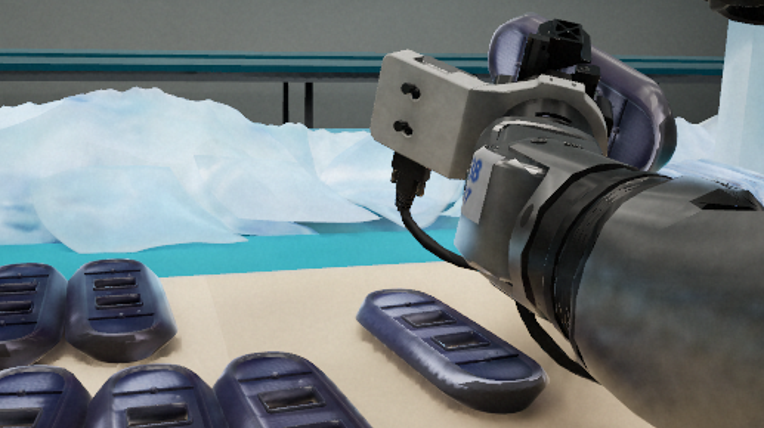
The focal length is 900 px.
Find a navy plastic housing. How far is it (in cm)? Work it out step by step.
Pixel: (110, 319)
Edges: (65, 311), (172, 311)
Size in the image = 172 - 65 = 107 px
Actual size ≈ 6.2 cm
Depth = focal length * actual size / size in the image = 900 * 6.2 / 107 = 52.1 cm
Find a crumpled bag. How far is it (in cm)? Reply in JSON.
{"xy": [244, 133], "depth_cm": 94.8}
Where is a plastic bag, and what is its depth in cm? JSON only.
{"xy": [124, 197], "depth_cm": 79.8}
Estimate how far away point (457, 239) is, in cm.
33.9
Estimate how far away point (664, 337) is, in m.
0.229
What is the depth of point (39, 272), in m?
0.592
